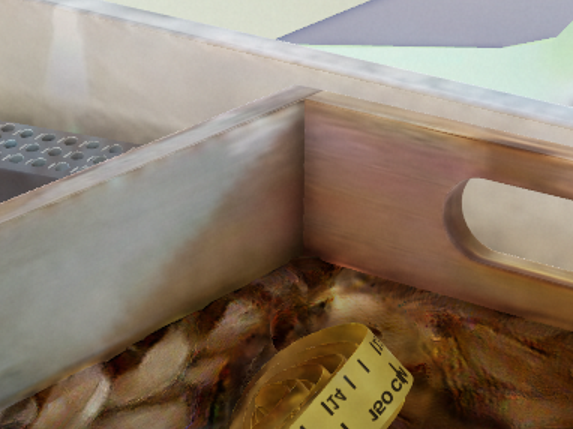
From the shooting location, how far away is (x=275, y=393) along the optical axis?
0.521 metres

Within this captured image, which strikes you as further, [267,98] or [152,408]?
[267,98]

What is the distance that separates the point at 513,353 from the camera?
1.703ft

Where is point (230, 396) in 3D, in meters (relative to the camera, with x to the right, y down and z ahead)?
(-0.015, 0.050, 0.532)

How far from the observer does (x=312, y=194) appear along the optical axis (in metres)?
0.548

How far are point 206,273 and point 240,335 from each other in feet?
0.079

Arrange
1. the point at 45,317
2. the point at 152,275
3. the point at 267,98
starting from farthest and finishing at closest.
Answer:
the point at 267,98 > the point at 152,275 > the point at 45,317

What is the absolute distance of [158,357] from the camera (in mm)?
502

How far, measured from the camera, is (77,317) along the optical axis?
47.9 centimetres

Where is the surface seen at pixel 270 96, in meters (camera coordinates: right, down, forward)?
(-0.004, -0.032, 0.541)

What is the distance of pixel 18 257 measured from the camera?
17.95 inches

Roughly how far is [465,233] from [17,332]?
13.4 cm

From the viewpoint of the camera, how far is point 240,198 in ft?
1.724

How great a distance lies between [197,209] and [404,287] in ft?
0.216

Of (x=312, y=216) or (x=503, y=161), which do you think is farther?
(x=312, y=216)

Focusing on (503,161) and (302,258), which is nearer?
(503,161)

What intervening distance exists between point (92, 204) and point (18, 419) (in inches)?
2.16

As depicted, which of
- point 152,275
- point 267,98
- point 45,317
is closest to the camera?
point 45,317

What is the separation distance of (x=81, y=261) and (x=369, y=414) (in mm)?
87

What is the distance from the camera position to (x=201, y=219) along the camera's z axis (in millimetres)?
513

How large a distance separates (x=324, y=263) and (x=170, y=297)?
0.197 ft

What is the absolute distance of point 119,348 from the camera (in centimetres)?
49.6

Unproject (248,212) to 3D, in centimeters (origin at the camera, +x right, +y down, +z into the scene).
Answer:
(-1.0, -0.1, 53.0)
